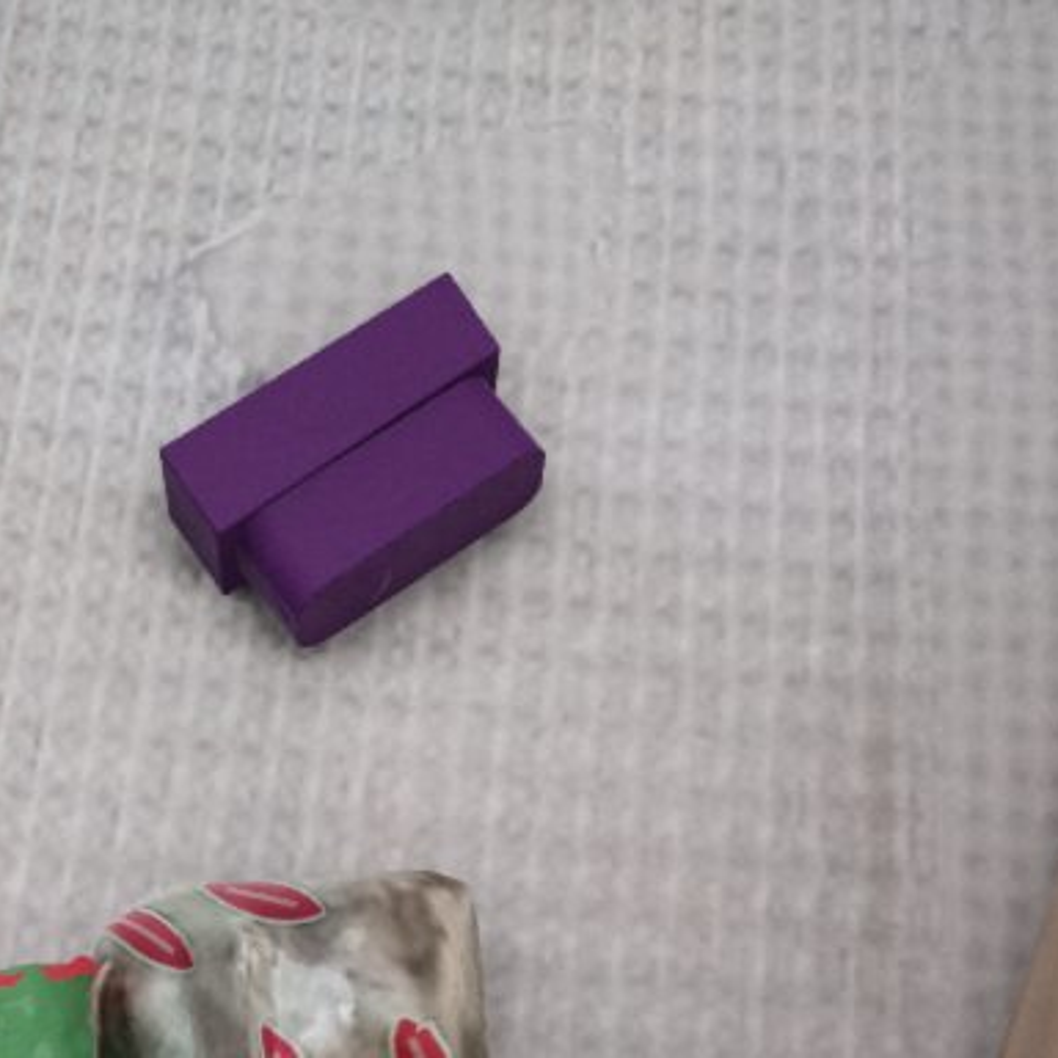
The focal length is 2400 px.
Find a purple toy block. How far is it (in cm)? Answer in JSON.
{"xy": [370, 455], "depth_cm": 42.1}
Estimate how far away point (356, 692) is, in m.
0.429
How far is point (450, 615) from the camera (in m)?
0.436
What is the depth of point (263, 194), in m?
0.473
